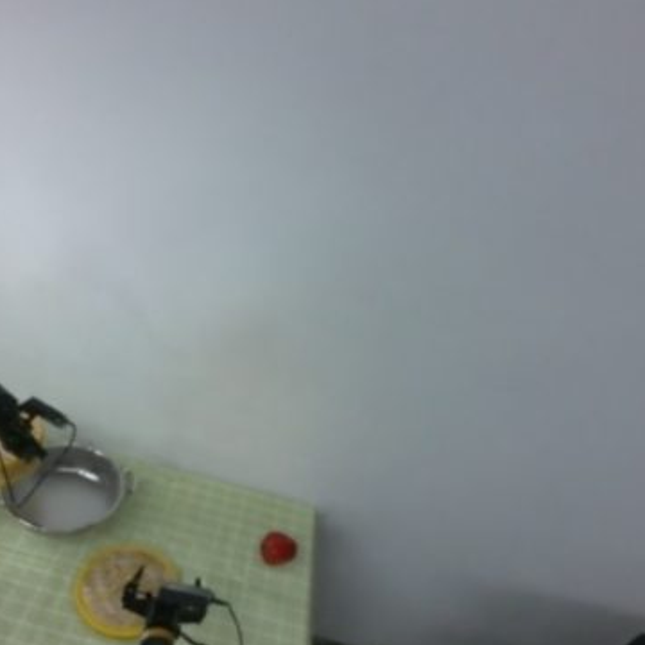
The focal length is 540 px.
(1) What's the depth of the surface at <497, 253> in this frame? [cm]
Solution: 116.2 cm
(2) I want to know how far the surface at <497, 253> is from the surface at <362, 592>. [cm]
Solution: 112.6 cm
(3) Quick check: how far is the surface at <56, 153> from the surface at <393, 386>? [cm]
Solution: 88.1 cm
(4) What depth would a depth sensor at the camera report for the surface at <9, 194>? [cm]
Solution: 111.0 cm
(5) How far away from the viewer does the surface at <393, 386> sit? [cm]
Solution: 130.7 cm
